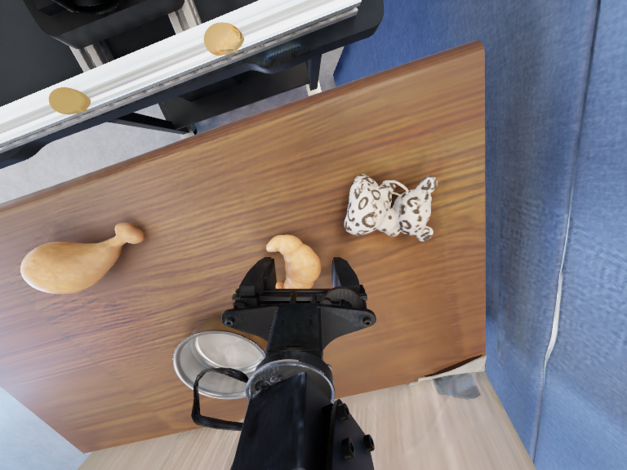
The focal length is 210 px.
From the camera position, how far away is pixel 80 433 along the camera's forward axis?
0.302 metres

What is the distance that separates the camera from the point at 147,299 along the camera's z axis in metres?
0.223

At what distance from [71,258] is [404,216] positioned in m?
0.272

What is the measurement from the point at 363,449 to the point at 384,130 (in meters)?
0.195

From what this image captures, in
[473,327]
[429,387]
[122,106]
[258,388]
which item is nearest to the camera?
[258,388]

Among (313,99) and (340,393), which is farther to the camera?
(340,393)

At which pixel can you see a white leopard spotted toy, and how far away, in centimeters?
[369, 206], 15.3 centimeters

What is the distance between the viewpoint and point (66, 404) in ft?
0.916

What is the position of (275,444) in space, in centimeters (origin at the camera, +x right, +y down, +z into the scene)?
(-1.3, 7.0, 7.0)

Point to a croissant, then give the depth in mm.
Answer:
(291,246), 185 mm

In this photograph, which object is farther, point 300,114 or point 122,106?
point 122,106

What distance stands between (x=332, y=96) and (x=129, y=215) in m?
0.205

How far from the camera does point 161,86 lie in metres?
0.199

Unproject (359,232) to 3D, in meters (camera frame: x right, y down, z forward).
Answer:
(0.036, -0.002, 0.163)

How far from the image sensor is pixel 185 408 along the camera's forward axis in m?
0.287

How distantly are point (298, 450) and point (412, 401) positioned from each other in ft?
0.886

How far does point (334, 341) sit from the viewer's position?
0.250m

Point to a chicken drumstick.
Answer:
(50, 275)

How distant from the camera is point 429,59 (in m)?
0.156

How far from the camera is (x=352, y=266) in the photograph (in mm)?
214
